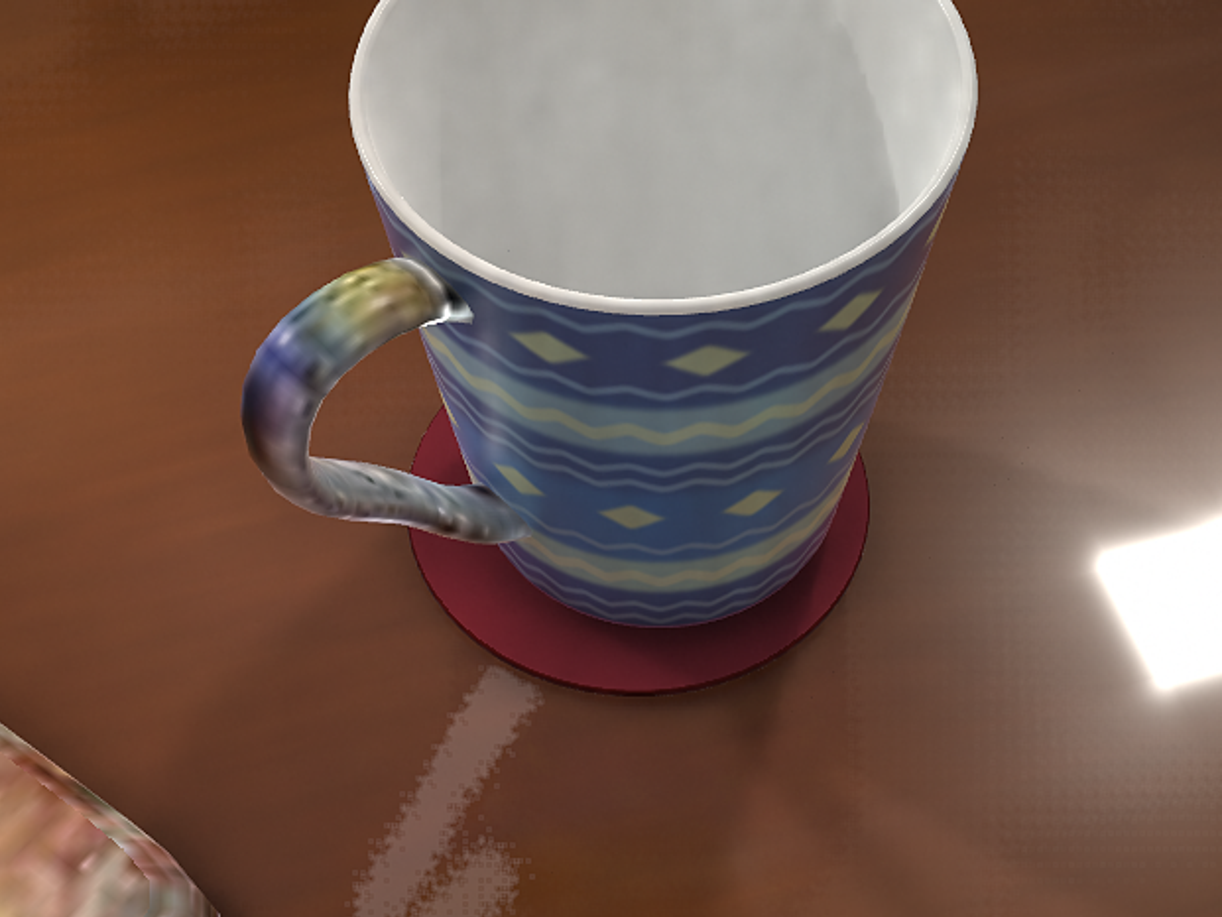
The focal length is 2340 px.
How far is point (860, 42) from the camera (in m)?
0.386
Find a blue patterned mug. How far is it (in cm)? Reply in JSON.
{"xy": [575, 256], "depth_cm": 43.8}
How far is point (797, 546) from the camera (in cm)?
41.3
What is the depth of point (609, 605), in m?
0.417
